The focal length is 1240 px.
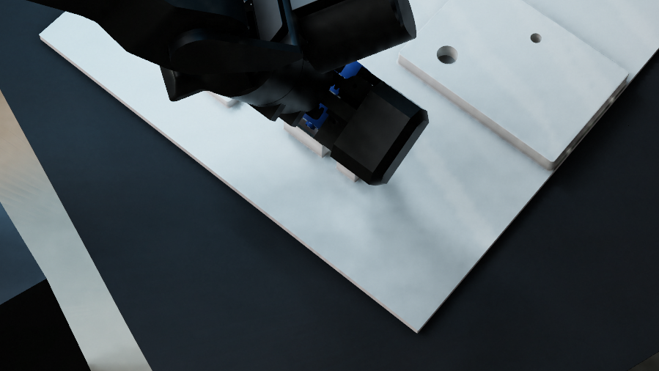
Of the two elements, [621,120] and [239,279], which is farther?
[621,120]

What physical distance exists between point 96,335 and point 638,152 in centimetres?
74.5

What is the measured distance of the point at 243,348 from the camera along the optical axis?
880 mm

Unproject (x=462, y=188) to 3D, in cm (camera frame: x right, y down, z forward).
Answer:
(10.1, 0.2, 93.3)

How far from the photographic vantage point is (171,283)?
0.901m

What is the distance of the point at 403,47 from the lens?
0.972 meters

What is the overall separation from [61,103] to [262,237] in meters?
0.194

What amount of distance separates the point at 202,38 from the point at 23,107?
343mm

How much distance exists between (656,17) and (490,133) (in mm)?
180

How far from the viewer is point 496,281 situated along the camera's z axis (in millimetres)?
907

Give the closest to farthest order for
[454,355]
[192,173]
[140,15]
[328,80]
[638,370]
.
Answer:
[140,15] → [328,80] → [454,355] → [192,173] → [638,370]

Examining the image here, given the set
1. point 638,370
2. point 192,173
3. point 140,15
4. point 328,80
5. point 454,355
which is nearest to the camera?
point 140,15

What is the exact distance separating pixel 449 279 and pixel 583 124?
0.536 ft

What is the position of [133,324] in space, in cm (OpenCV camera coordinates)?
(-14.0, 9.9, 88.6)

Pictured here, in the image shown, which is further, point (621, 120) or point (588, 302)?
point (621, 120)

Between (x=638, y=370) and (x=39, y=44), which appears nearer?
(x=39, y=44)

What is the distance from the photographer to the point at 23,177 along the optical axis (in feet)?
5.079

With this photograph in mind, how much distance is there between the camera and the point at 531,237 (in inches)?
36.35

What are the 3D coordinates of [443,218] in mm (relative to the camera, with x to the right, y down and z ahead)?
(85, 24, 922)

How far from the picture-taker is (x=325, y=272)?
2.976 feet

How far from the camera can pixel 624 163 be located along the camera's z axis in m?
0.953

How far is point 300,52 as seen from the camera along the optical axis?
695 mm

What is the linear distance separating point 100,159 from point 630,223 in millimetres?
404
